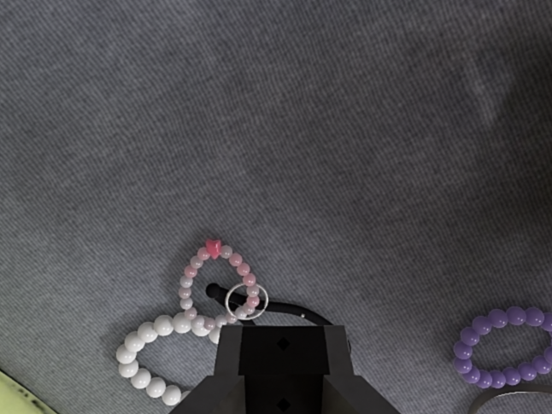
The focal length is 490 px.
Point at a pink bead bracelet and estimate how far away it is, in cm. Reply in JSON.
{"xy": [237, 259], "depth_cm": 24.1}
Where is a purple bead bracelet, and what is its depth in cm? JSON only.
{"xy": [478, 377], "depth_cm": 26.7}
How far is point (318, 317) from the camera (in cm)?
26.1
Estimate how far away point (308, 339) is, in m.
0.108
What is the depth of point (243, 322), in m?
0.262
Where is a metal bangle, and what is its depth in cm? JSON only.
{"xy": [551, 390], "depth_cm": 27.7}
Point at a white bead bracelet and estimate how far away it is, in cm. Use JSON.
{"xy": [130, 362], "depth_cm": 27.1}
